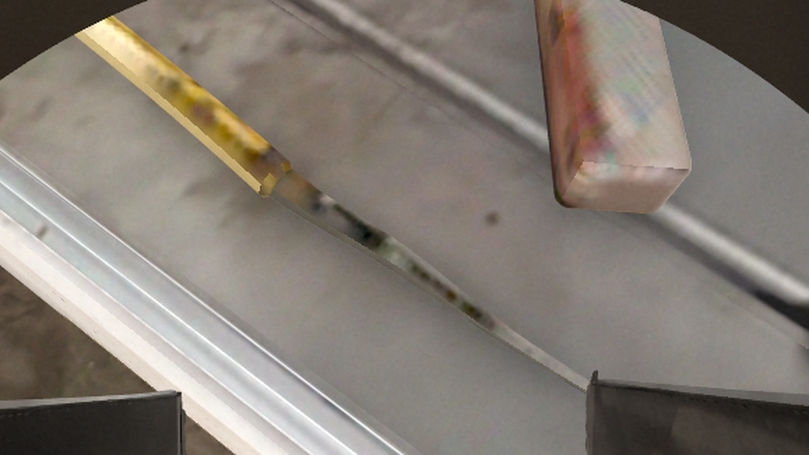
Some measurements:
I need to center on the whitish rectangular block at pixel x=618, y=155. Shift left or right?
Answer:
Right
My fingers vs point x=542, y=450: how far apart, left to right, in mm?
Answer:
39 millimetres right
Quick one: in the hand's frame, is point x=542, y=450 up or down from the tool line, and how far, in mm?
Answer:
34 millimetres down
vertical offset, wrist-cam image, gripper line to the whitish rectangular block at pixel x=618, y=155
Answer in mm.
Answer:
40 millimetres up
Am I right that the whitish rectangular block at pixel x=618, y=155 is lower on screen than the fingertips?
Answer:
No
